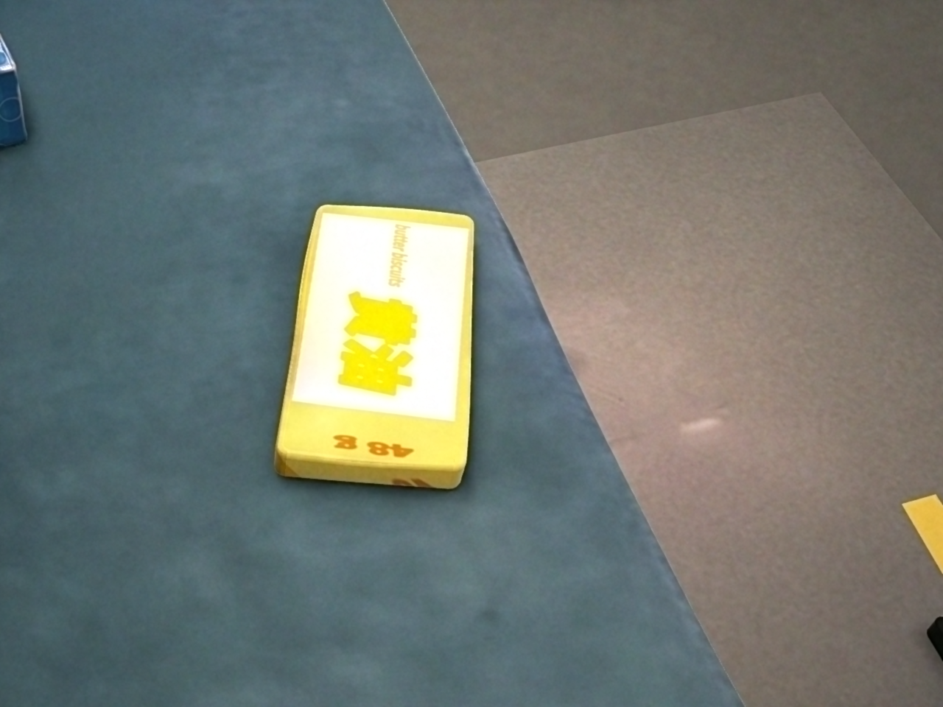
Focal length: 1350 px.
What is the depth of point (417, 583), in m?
0.54
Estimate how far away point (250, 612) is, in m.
0.53
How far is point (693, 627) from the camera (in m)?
0.55
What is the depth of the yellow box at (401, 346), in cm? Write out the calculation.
Real span ≈ 7.7 cm
Edge pixels: (294, 338), (470, 352)
Span in the image = √((470 − 294)² + (352 − 338)²) = 177 px
Distance = focal length × real span / span in the image = 1350 × 7.7 / 177 = 58.7 cm
